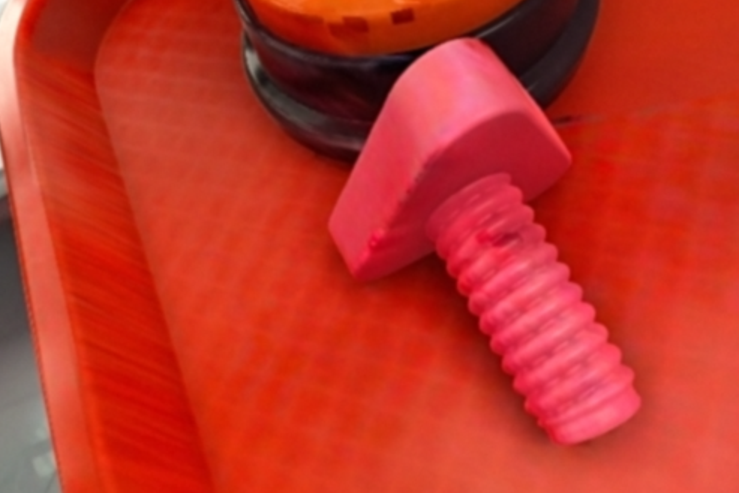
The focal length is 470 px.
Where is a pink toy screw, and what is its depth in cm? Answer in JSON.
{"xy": [462, 125], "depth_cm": 5.9}
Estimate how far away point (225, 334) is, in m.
0.10
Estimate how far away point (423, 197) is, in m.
0.07
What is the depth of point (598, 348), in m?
0.07
